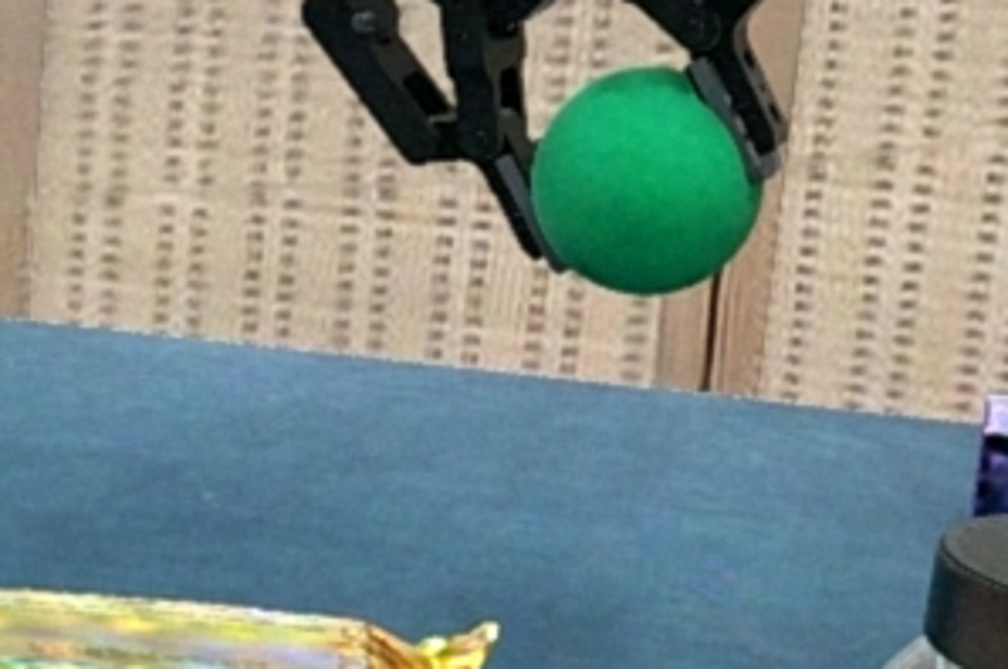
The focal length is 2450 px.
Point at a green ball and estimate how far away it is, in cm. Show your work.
Location: (637, 160)
Edges: (574, 95), (703, 282)
Size in the image = sqrt((703 - 574)^2 + (282 - 95)^2) = 227 px
True size: about 6.2 cm
Distance = focal length * true size / size in the image = 2450 * 6.2 / 227 = 66.9 cm
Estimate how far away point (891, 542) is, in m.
0.83
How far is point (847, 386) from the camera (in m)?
1.46
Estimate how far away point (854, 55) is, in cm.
141.8
